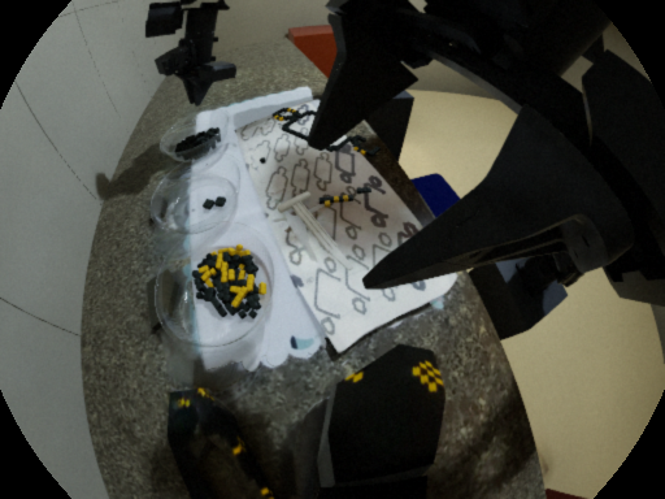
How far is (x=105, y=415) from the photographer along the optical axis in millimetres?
197

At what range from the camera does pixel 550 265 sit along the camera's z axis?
0.261m

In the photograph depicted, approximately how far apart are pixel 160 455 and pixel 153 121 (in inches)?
32.53

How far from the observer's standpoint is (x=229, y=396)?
9.45 inches

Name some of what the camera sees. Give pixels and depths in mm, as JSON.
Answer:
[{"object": "clear bowl", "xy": [181, 320], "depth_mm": 267}, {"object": "printed paper sheet", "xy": [327, 296], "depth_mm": 297}]

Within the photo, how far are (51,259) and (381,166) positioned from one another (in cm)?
61.2

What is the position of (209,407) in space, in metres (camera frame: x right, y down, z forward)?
(-0.137, 0.176, 0.215)

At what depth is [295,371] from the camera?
0.854ft

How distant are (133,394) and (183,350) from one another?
0.381 feet

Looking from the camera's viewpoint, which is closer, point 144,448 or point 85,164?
point 144,448

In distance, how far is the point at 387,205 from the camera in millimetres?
369

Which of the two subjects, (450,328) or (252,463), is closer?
(252,463)

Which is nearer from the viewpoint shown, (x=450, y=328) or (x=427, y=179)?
(x=450, y=328)

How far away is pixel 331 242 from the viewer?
33.4cm

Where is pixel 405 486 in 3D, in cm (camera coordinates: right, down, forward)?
(6.3, 20.3, 13.7)

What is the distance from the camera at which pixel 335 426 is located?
169mm

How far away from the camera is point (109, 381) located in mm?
225

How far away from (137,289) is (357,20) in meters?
0.422
